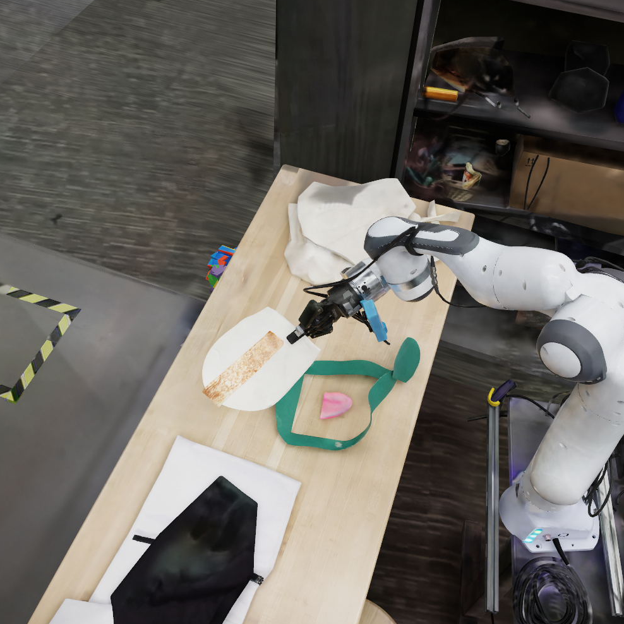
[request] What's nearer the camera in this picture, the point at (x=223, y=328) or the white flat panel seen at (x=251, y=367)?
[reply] The white flat panel seen at (x=251, y=367).
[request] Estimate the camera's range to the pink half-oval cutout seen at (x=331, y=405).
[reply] 5.4 feet.
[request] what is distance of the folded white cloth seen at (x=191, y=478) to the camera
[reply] 5.0 feet.
